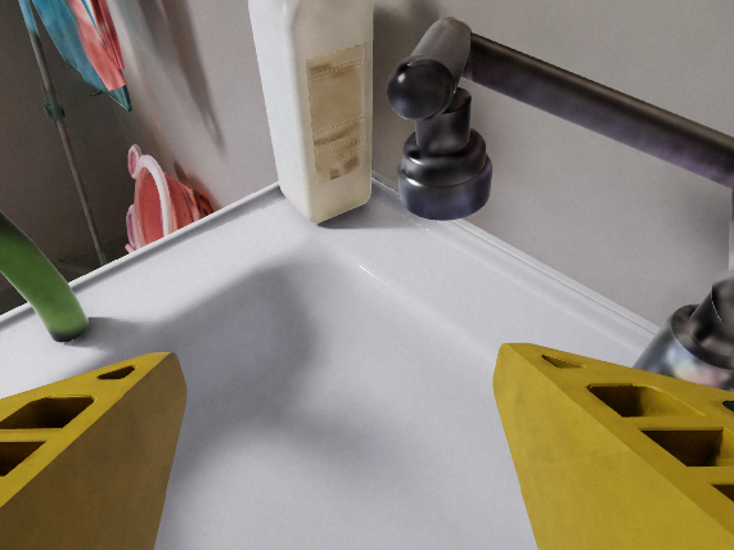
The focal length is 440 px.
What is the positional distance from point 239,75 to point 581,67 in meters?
0.507

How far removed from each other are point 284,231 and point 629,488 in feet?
1.404

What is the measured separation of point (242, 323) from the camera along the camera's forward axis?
1.403ft

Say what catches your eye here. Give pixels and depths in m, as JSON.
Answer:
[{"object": "white bottle", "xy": [324, 37], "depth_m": 0.335}, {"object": "green tube", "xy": [45, 293], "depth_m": 0.317}, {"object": "mop", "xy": [53, 109], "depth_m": 0.994}]

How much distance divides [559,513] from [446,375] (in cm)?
32.0

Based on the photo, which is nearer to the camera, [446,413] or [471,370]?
[471,370]

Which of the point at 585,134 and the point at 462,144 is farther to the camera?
the point at 585,134

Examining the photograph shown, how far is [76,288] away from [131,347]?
8.8 cm

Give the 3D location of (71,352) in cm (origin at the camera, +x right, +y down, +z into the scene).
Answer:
(-25.4, 6.7, 35.0)

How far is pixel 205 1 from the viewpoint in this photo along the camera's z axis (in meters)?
0.612

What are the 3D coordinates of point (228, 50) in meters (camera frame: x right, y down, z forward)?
(-0.211, -0.338, 0.633)

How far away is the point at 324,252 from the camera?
0.444 m

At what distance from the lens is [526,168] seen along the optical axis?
14.67 inches

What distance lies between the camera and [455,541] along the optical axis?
374 mm

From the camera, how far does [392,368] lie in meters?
0.435

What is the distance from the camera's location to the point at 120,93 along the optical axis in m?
0.884

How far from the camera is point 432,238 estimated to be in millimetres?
454

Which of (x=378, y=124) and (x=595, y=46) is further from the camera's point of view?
(x=378, y=124)
